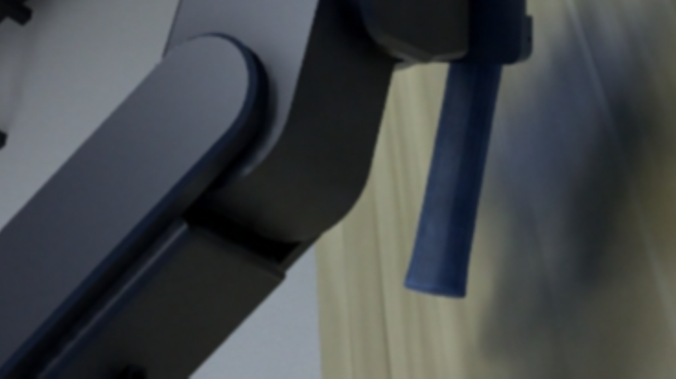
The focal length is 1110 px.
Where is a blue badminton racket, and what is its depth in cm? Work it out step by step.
Position in the image: (446, 238)
Edge pixels: (427, 173), (482, 182)
Apparent size = sqrt((482 - 427)^2 + (182 - 173)^2) = 56 px
Physical size: about 2.5 cm
Depth = focal length * physical size / apparent size = 1110 * 2.5 / 56 = 49.6 cm
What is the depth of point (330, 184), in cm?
36.5
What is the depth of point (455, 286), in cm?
48.5
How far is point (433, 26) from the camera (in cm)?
40.0
